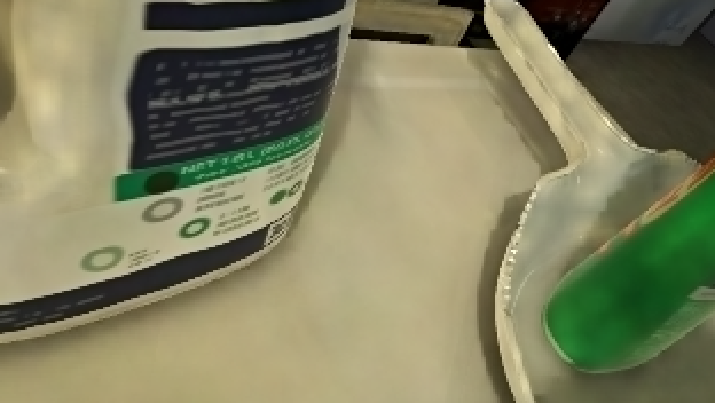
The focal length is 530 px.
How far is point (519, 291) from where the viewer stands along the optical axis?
0.258m

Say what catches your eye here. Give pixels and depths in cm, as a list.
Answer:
- green spray bottle (668, 259): 19.6 cm
- white bottle (173, 147): 14.6 cm

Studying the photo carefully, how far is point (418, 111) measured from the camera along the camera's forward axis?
1.073 ft

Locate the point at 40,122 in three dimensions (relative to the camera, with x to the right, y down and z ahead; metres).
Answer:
(-0.065, -0.019, 0.126)

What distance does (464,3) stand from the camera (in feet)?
3.019

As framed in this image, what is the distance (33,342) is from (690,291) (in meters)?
0.232

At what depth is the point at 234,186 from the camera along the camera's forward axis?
175mm

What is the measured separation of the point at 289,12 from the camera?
0.416 feet

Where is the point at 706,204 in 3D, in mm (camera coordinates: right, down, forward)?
(132, 1, 179)

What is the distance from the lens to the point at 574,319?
23.1 centimetres

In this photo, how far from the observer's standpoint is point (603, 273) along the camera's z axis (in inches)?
8.77

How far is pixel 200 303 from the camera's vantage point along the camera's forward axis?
0.703 feet
